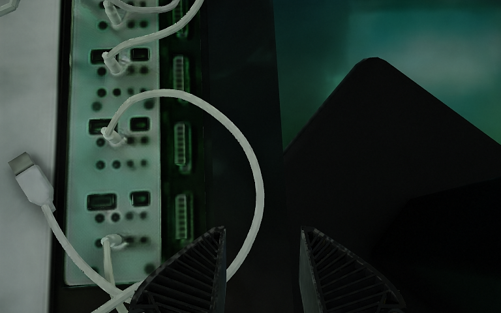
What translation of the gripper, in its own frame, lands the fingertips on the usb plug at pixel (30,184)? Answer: 5.5 inches to the left, 0.5 inches down and 3.3 inches forward.
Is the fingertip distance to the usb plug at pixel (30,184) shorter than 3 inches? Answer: No.
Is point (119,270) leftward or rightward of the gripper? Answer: Left.
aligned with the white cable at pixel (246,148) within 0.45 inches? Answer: No.
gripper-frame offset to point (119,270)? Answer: 3.4 inches to the left, 2.6 inches down and 2.8 inches forward.
